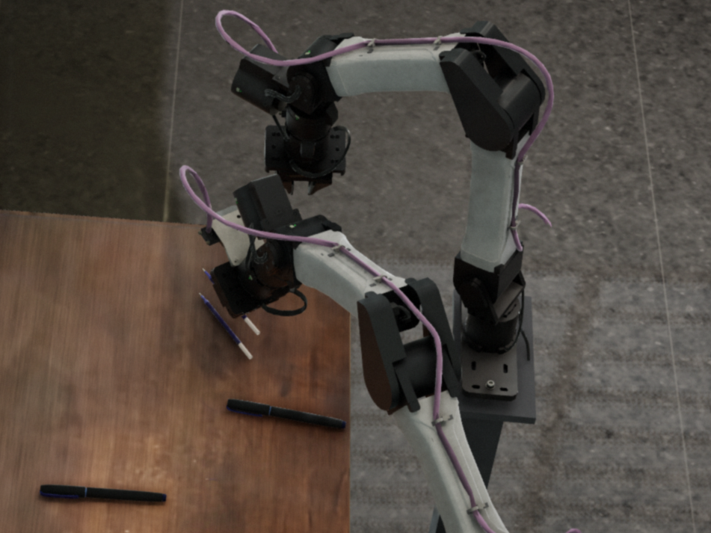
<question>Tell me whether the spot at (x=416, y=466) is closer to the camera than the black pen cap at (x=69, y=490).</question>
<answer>no</answer>
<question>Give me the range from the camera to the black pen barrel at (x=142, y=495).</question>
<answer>roughly 2.80 meters</answer>
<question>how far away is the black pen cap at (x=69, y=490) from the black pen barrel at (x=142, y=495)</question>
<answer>roughly 0.09 meters</answer>
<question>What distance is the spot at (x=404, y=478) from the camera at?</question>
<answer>roughly 3.84 meters</answer>
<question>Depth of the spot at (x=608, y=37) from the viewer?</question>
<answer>roughly 4.68 meters</answer>
